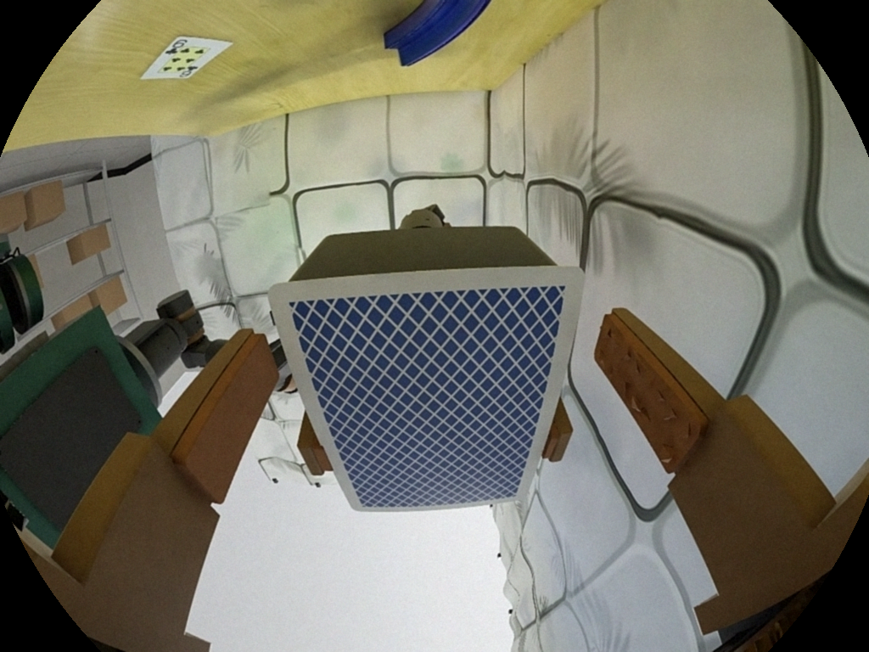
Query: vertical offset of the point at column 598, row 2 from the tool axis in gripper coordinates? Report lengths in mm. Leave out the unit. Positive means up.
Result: 198
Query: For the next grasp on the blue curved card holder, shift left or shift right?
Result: right
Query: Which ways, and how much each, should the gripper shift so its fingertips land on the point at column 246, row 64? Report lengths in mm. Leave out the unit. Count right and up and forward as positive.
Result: [-193, 171, 292]
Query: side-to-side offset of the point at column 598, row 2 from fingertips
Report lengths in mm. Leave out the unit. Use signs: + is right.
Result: 146
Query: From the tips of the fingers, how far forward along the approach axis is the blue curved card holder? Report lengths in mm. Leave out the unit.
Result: 234
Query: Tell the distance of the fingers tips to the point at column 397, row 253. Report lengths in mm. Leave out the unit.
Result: 107
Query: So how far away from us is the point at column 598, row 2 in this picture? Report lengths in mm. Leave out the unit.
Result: 144
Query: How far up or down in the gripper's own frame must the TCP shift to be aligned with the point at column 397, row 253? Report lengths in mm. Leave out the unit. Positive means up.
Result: -12
